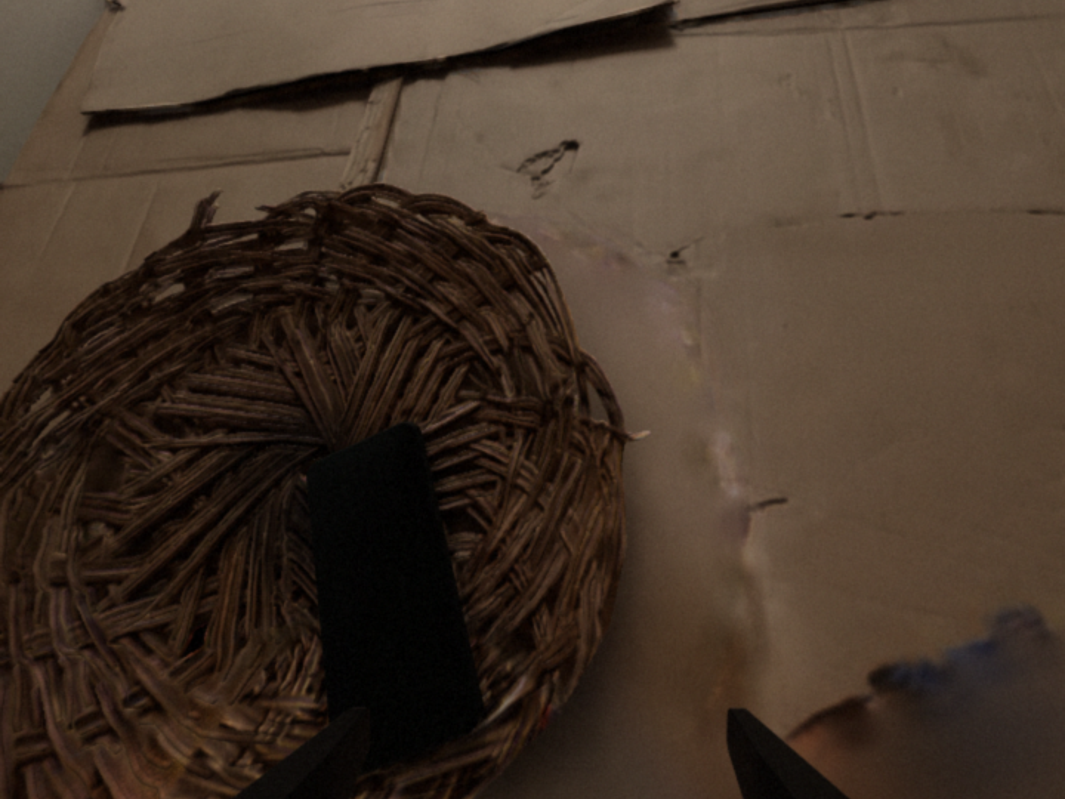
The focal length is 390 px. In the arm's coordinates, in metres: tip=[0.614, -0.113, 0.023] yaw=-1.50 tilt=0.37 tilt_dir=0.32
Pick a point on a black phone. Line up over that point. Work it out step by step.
Black phone: at (419, 702)
Spot straight below the gripper: (577, 625)
Gap right in the picture ≈ -0.080 m
Gap up in the picture ≈ -0.036 m
Picture right, in the arm's axes = (cos(yaw), sin(yaw)) = (cos(-1.50), sin(-1.50)) = (0.071, -0.997)
Picture up, in the arm's axes = (-sin(yaw), cos(yaw)) = (0.997, 0.071)
Move = gap right · picture right + gap up · picture up = -0.080 · (0.071, -0.997) + (-0.036) · (0.997, 0.071) = (-0.042, 0.077) m
Goal = tip + move = (0.614, -0.113) + (-0.042, 0.077) = (0.572, -0.036) m
Distance to move = √((-0.042)² + 0.077²) = 0.088 m
Lined up to begin with (within 0.02 m)? 0.088 ≥ 0.02, so no
